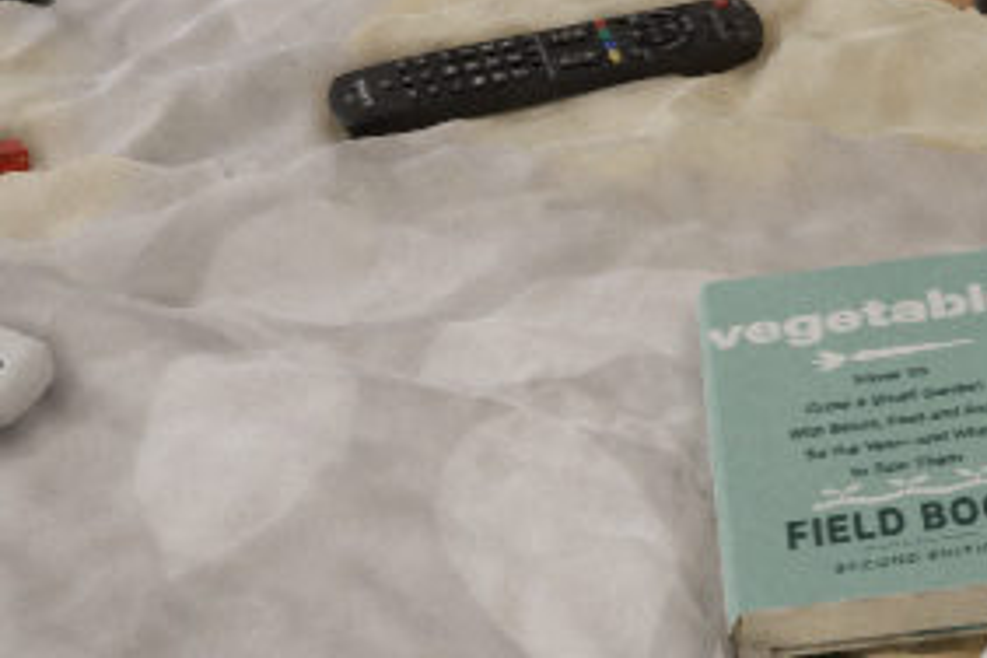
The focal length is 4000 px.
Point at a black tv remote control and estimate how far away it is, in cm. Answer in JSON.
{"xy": [439, 92], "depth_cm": 193.7}
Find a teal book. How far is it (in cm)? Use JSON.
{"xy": [845, 383], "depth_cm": 170.1}
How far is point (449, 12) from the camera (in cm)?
201.1
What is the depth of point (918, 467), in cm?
164.5
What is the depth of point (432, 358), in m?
1.772
